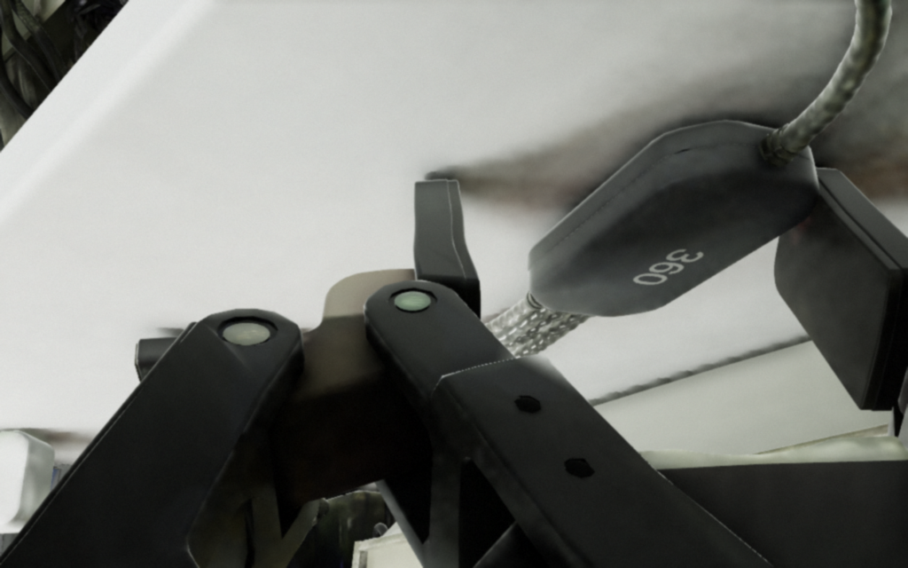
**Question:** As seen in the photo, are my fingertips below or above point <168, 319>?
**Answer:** In the photo, the fingertips are above point <168, 319>.

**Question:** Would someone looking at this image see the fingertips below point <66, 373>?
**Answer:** No.

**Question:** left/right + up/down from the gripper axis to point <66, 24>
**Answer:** Move 21.1 cm to the left and 5.6 cm down.

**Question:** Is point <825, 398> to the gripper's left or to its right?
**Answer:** Easy: right.

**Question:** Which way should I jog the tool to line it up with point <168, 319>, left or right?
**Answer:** Left.

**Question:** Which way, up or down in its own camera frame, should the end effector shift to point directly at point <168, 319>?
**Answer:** Looks like down.

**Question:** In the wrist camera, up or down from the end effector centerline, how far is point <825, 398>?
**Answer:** 4.4 cm down relative to the gripper axis.

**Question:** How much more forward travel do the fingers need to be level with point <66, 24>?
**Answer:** Looks like 37.8 cm.

